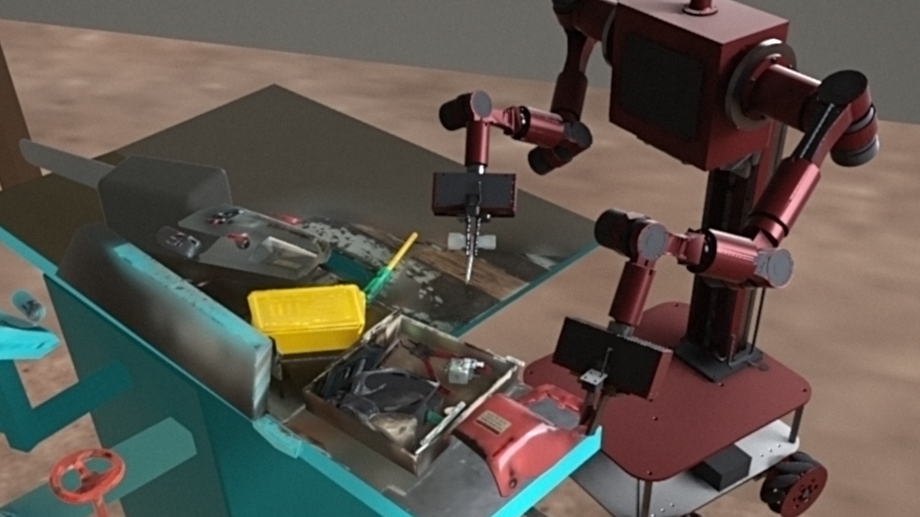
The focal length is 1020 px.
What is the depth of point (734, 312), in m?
2.572
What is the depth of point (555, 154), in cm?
222.2
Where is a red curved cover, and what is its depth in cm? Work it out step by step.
Pixel: (522, 430)
Edges: (491, 396), (556, 464)
Span in the image = sqrt((556 - 491)^2 + (464 - 396)^2) = 94 px
Real span ≈ 13.6 cm
Distance = focal length * real span / span in the image = 1020 * 13.6 / 94 = 147.6 cm
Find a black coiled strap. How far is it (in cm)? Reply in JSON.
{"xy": [426, 384], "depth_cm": 165.7}
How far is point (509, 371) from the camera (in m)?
1.687
